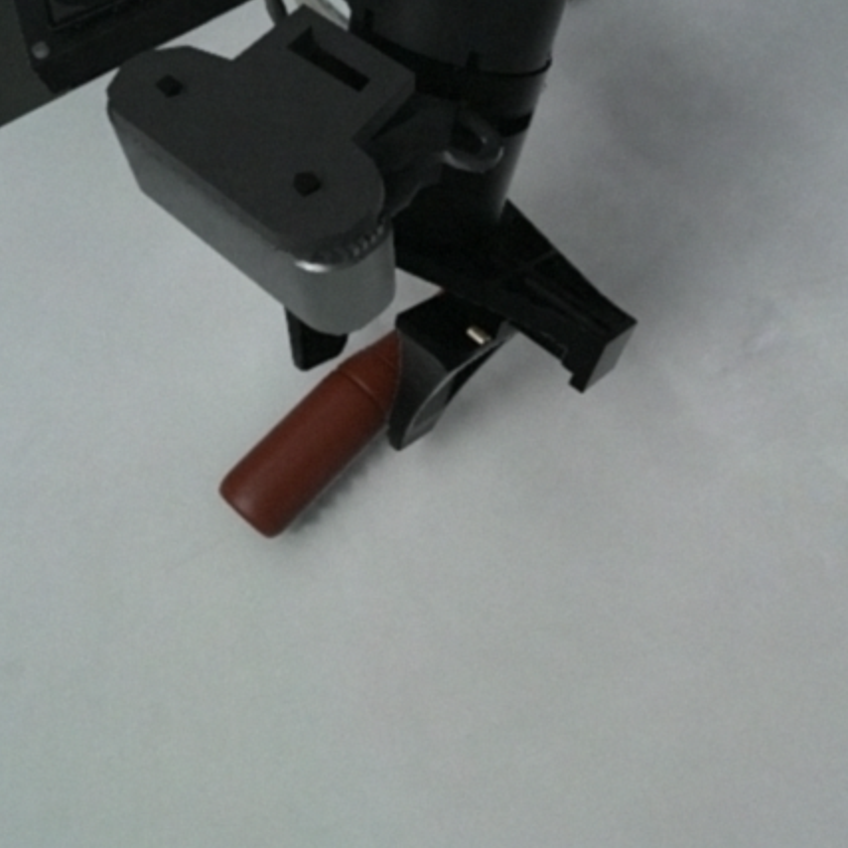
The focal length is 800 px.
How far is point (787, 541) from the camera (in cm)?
27.6
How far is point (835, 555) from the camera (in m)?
0.270
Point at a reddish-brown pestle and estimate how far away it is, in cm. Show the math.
Location: (326, 425)
Opposite edges: (297, 403), (355, 460)
Size in pixels = √((355 − 297)² + (460 − 403)²) = 81 px
Physical size ≈ 3.1 cm
Distance from the camera = focal length × physical size / size in pixels = 800 × 3.1 / 81 = 30.6 cm
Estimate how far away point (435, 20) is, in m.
0.190
